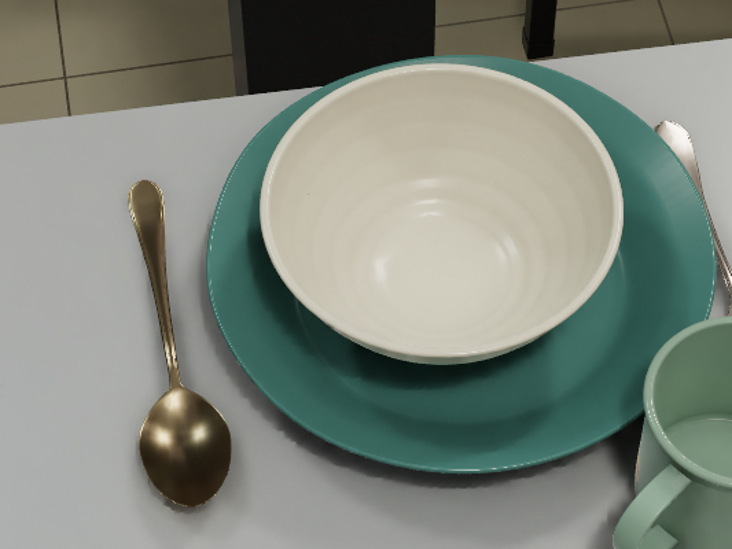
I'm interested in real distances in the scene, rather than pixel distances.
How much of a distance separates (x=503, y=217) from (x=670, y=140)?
11.3cm

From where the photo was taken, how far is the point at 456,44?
216.2cm

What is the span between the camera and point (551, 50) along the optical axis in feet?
7.035

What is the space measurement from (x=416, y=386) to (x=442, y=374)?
1.4 centimetres

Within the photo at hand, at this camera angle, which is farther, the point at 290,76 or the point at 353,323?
the point at 290,76

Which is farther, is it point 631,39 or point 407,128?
point 631,39

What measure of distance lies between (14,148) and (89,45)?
104.1cm

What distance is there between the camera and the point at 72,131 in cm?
114.7

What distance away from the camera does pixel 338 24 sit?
5.172 ft

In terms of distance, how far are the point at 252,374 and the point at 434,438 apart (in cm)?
9.0

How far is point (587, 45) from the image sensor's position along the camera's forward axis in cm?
215.9

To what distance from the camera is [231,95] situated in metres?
2.128

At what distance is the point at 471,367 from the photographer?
1.054m

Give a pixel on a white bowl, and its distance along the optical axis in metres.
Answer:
[438,265], 1.077 metres

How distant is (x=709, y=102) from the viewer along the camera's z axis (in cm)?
115.4

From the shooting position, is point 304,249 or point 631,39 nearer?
point 304,249

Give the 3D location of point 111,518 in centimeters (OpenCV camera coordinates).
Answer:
(-11.8, 11.3, 101.7)

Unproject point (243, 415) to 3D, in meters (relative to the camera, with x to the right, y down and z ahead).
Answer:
(-0.059, 0.067, 1.048)
